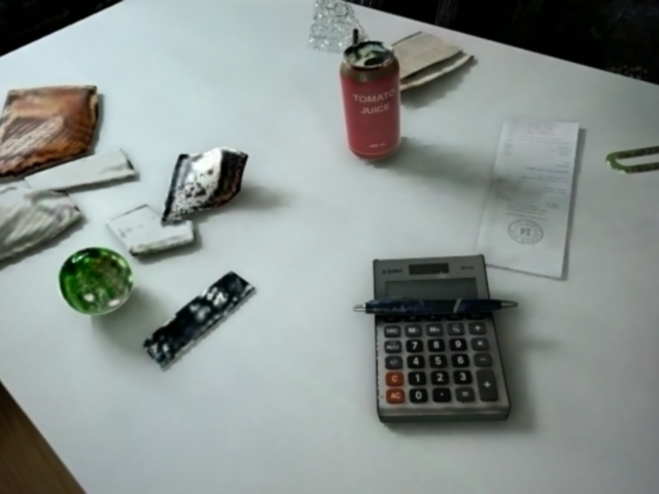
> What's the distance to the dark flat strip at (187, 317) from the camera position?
I'd estimate 46.1 centimetres.
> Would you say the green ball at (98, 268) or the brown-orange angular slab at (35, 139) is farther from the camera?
The brown-orange angular slab is farther.
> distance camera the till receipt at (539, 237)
About 47.0 centimetres.
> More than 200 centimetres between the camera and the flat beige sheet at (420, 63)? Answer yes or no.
No
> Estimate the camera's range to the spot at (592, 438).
I'd estimate 34.5 centimetres.
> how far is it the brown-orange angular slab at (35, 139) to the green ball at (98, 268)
About 33.7 centimetres.
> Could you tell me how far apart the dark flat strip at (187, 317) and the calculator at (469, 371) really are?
Estimated: 26.2 centimetres.
